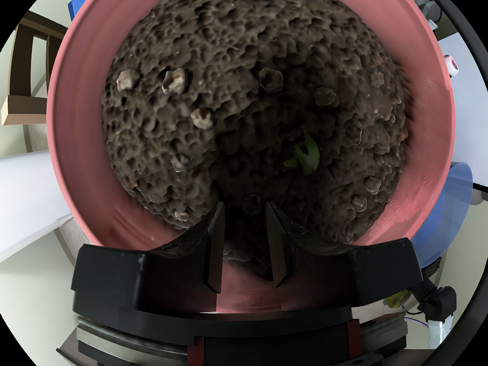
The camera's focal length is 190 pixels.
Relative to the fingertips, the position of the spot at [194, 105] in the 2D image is higher.
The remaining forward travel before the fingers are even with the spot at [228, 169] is 2.0 centimeters.
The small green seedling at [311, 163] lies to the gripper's right.
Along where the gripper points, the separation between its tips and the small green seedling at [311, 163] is 1.5 centimeters.
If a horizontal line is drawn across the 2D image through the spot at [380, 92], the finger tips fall below it.
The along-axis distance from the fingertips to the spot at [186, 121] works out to 4.2 centimeters.
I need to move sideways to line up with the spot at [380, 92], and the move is 11.6 centimeters to the right.
